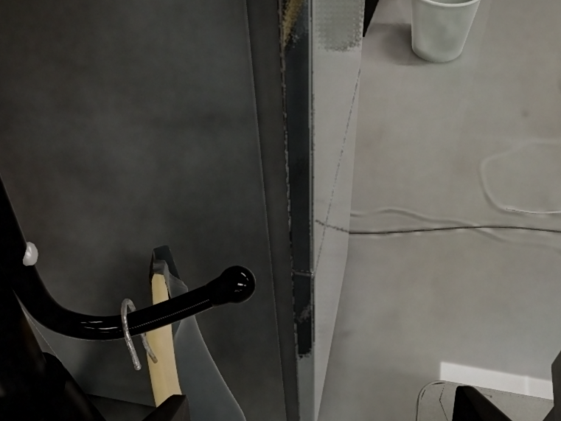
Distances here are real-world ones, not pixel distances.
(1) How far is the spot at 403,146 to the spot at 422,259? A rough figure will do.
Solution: 45 centimeters
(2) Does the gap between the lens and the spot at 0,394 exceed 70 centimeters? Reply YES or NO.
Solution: NO
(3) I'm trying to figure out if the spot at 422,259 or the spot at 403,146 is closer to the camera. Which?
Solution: The spot at 422,259
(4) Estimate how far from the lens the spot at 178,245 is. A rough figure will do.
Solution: 82 centimeters
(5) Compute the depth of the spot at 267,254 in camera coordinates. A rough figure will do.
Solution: 79 centimeters
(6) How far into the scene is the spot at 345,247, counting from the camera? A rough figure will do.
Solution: 144 centimeters
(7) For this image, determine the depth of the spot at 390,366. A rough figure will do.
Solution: 141 centimeters
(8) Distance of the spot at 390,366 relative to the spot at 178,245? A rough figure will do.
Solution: 78 centimeters
